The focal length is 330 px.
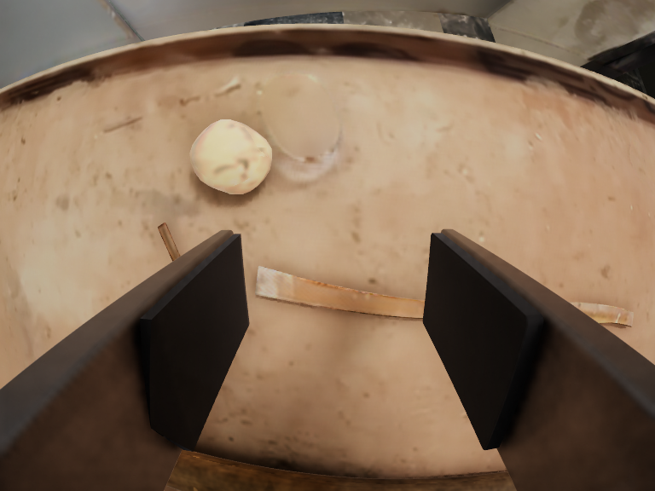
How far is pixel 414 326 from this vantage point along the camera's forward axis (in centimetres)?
14.6

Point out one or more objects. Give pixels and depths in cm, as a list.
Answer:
- long thin wooden strip (294, 287): 14.3 cm
- small wooden stick (167, 240): 14.9 cm

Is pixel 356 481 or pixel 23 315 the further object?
pixel 23 315

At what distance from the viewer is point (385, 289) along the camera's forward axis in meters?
0.15

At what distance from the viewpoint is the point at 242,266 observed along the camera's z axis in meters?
0.09

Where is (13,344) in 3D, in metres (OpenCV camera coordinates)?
(-0.221, 0.070, 0.151)

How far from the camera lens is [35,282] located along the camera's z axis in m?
0.15

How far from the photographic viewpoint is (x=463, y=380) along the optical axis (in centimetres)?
6.1

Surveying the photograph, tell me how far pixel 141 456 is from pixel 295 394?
4.60 inches

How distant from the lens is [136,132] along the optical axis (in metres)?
0.16

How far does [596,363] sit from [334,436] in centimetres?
14.3

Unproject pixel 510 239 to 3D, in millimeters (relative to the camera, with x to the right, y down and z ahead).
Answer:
(90, -3, 147)

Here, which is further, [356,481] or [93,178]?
[93,178]

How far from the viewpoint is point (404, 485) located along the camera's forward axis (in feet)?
0.42

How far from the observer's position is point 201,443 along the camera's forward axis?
0.14 meters

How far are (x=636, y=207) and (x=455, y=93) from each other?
14.0 centimetres

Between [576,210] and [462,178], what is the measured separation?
0.07m
